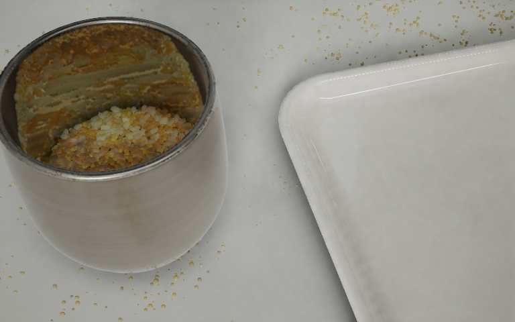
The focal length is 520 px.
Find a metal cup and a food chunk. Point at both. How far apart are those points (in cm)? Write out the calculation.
Metal cup: pixel (153, 66), depth ≈ 19.3 cm
Food chunk: pixel (123, 120), depth ≈ 20.5 cm
Gap in the image plane ≈ 2.4 cm
Depth gap = 20.5 - 19.3 = 1.2 cm
Total distance = √(gap in the image plane² + depth gap²) = √(2.4² + 1.2²) = 2.7 cm
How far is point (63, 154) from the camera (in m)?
0.20
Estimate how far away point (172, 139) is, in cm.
19.7
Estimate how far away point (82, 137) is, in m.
0.20
